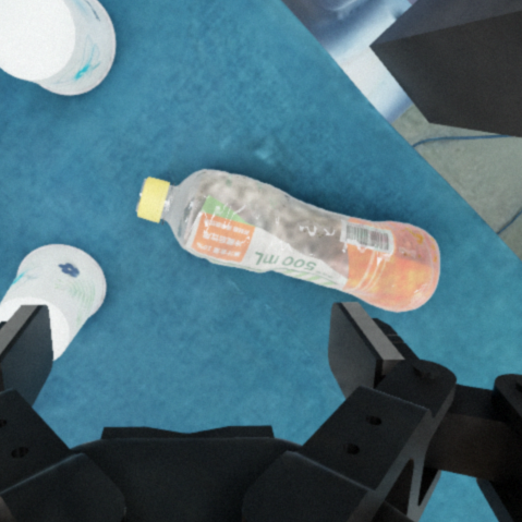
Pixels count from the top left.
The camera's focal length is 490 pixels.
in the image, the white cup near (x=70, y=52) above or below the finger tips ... above
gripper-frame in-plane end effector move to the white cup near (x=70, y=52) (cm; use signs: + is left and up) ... [7.0, 9.4]
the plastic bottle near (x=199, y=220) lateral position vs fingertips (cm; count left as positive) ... -0.5
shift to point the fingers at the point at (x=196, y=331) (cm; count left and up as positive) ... [-0.3, -12.3]
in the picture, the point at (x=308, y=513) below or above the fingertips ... below
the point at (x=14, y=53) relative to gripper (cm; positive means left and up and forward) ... [10.2, 9.4, 16.0]
